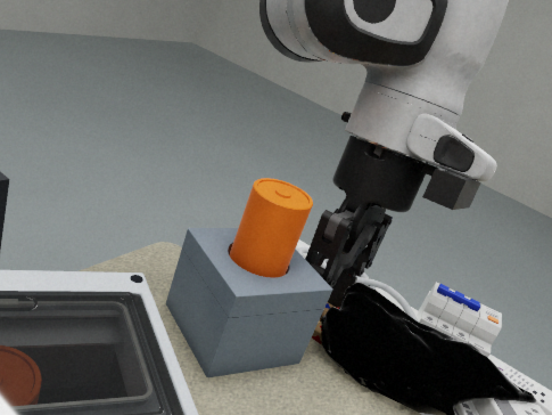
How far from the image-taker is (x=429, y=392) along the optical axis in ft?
1.543

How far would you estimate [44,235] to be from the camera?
1.855 metres

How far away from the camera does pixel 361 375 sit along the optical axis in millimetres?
489

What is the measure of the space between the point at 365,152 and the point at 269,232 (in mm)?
126

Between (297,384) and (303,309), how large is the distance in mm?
65

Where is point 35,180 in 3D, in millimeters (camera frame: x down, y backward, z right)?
(-104, -2153, -939)

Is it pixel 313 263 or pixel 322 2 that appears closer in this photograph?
pixel 322 2

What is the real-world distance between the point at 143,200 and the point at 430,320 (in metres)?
1.822

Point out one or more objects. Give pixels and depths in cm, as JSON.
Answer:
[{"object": "grey block", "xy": [276, 331], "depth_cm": 44.6}, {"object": "black bag", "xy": [352, 343], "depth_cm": 48.1}, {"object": "orange cylinder", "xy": [268, 206], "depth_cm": 41.7}]

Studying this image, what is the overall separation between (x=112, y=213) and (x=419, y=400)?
1819 millimetres

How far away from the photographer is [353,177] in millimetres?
497

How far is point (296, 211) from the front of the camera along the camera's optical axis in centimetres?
41.9

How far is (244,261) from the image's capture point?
439mm

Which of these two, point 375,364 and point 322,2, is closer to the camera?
point 322,2

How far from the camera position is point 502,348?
7.213ft

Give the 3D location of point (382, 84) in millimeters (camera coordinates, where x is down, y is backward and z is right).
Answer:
(-102, -480, 89)

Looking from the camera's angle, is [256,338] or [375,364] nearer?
[256,338]

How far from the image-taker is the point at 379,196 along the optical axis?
49.1 centimetres
